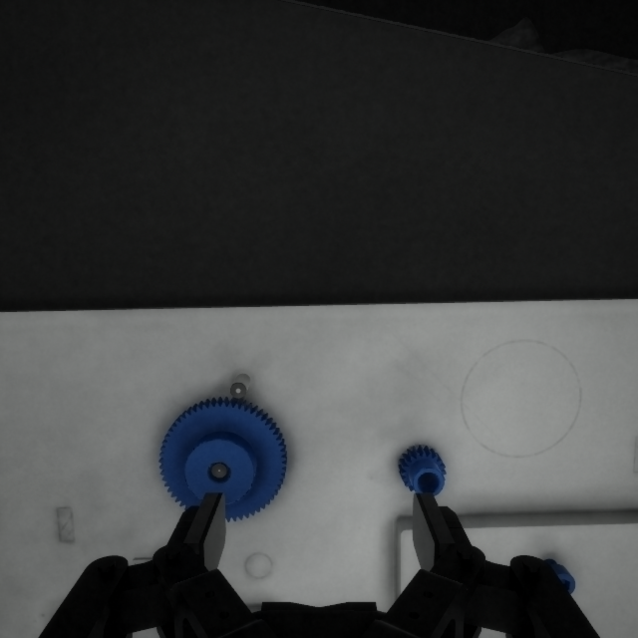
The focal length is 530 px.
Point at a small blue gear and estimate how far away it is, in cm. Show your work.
Location: (418, 463)
Edge pixels: (400, 464), (446, 474)
Size in pixels = sqrt((446 - 400)**2 + (474 - 464)**2) = 47 px
Real size ~ 2.3 cm
Depth = focal length * real size / size in pixels = 530 * 2.3 / 47 = 25.9 cm
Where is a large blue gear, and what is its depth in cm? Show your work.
Location: (190, 441)
Edge pixels: (163, 440), (284, 474)
Size in pixels = sqrt((284 - 163)**2 + (474 - 440)**2) = 126 px
Real size ~ 6.2 cm
Depth = focal length * real size / size in pixels = 530 * 6.2 / 126 = 26.1 cm
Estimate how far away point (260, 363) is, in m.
0.266
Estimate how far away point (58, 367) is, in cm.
26.4
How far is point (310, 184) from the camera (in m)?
0.261
